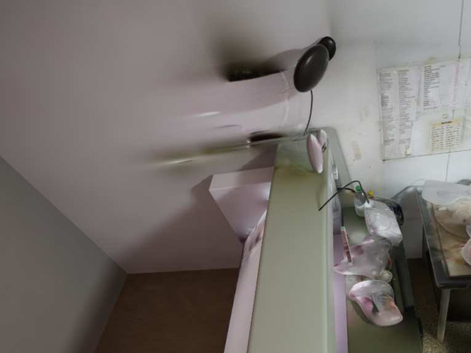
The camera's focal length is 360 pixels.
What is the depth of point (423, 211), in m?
2.083
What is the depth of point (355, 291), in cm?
188.2
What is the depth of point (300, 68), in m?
1.484
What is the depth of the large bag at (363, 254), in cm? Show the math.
Actual span ≈ 22.1 cm
Edge pixels: (361, 275), (366, 236)
Apparent span = sqrt((366 - 361)^2 + (275 - 236)^2) = 39 px
Distance = focal length * actual span / apparent span = 360 * 22.1 / 39 = 204.0 cm
